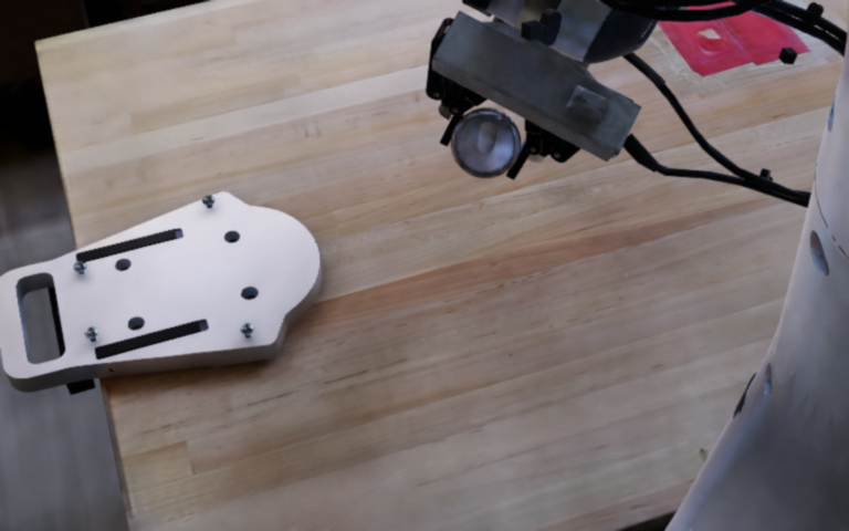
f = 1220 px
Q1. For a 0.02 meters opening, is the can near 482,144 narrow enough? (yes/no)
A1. No.

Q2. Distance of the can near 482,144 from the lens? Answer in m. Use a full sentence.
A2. Seen from the camera, the can near 482,144 lies at a depth of 0.914 meters.

